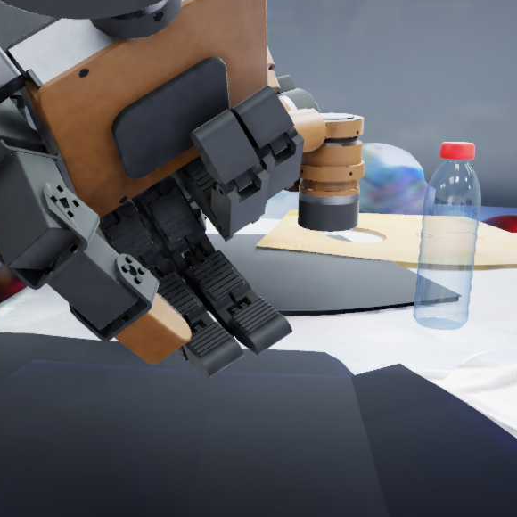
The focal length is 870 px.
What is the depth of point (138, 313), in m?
0.415
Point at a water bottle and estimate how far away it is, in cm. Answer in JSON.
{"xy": [445, 280], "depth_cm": 105.6}
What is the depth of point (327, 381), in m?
0.859
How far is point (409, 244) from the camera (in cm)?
155.3
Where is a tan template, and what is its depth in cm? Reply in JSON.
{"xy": [291, 236], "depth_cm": 159.1}
